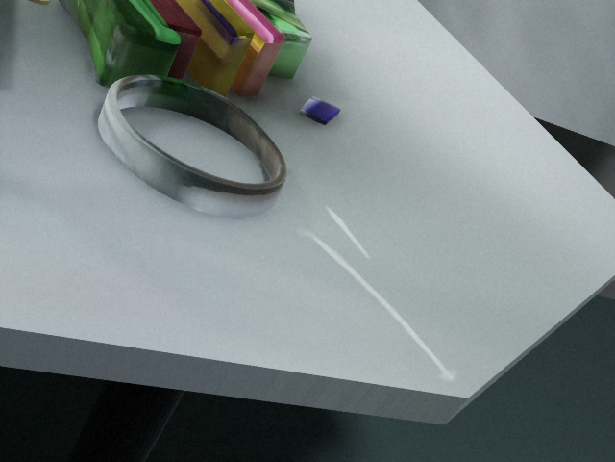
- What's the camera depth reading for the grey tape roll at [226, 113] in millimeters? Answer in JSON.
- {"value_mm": 422}
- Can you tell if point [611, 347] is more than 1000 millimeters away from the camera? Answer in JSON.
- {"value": true}
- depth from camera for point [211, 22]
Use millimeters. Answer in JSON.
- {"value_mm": 440}
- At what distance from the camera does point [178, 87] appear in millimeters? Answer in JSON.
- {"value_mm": 412}
